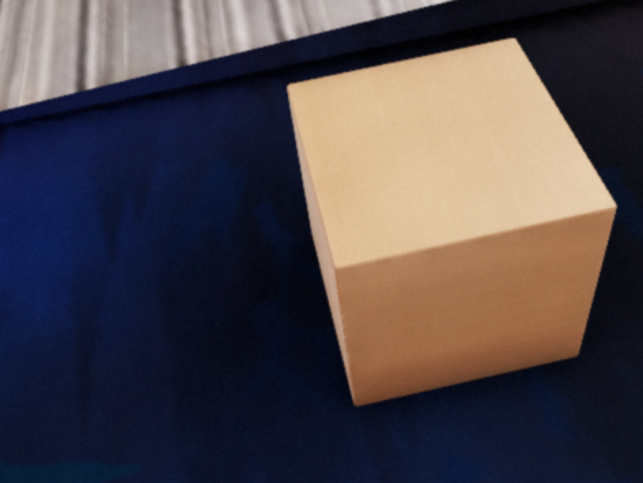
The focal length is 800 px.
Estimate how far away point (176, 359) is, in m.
0.22
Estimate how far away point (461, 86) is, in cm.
19.4
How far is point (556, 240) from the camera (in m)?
0.17
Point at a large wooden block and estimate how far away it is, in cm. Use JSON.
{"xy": [456, 226], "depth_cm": 16.5}
